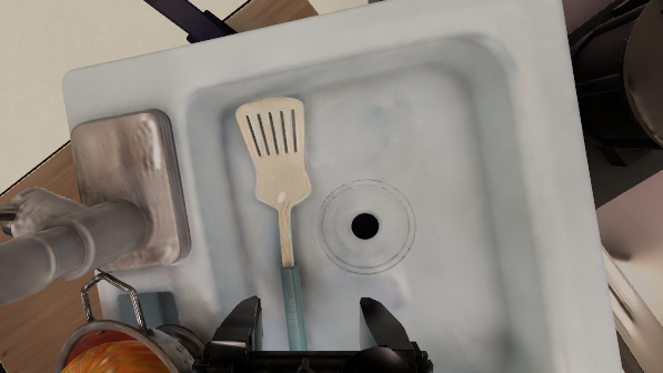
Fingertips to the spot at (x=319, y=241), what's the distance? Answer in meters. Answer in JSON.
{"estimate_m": 0.063}
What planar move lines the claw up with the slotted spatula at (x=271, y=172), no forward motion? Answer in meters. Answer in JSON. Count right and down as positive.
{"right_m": -0.027, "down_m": -0.072}
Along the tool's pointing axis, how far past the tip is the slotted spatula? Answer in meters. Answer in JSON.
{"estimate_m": 0.060}
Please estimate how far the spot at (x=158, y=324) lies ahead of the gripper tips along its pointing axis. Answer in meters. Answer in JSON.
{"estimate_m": 0.041}
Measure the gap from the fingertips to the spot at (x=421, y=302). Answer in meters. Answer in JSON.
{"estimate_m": 0.088}
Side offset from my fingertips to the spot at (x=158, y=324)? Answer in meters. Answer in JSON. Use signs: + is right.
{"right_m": -0.100}
